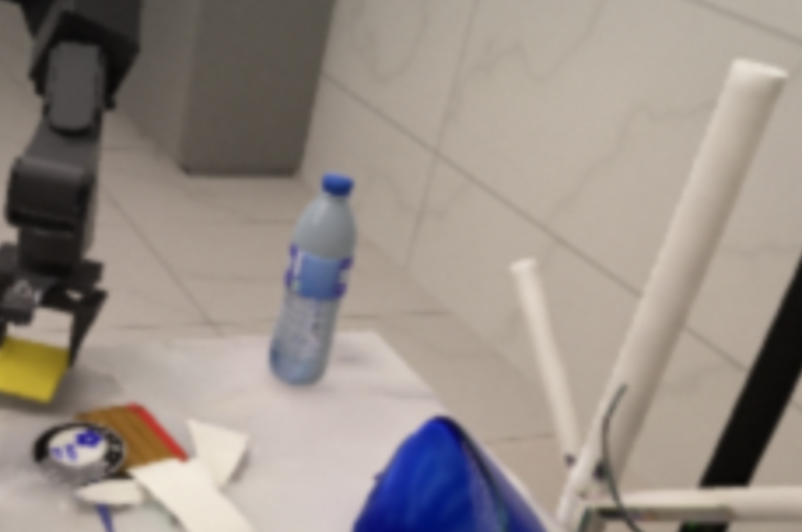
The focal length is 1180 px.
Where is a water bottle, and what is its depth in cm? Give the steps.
Location: (323, 225)
Edge pixels: (293, 384), (334, 196)
Size in pixels = √((334 - 293)² + (384 - 196)²) = 192 px
True size ≈ 20.1 cm
Depth = focal length · true size / size in pixels = 1180 · 20.1 / 192 = 123.5 cm
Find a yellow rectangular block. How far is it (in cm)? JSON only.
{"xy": [19, 376], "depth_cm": 112.7}
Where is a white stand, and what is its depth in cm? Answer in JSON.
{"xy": [656, 313], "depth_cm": 104.4}
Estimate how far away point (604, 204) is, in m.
2.68
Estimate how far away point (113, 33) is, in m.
1.18
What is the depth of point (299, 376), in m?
1.23
